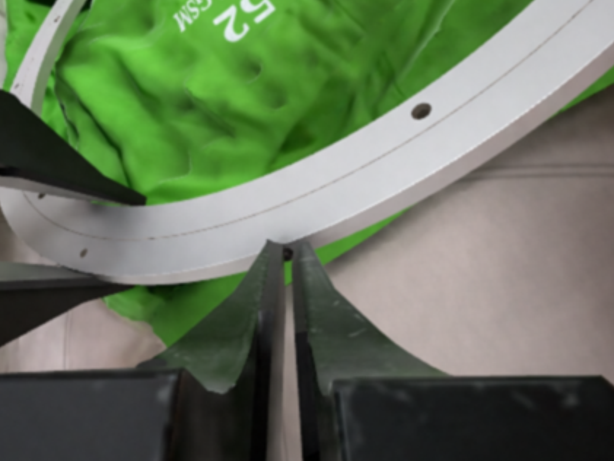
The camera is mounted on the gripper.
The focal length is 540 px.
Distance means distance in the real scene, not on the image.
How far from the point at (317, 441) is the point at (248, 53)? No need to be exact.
about 32 cm
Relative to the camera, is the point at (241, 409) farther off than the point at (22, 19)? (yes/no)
no
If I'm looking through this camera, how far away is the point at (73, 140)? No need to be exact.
about 38 cm
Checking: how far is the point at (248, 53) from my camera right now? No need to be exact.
about 36 cm
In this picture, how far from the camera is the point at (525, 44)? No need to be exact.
about 14 cm
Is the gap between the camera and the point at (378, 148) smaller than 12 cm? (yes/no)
no
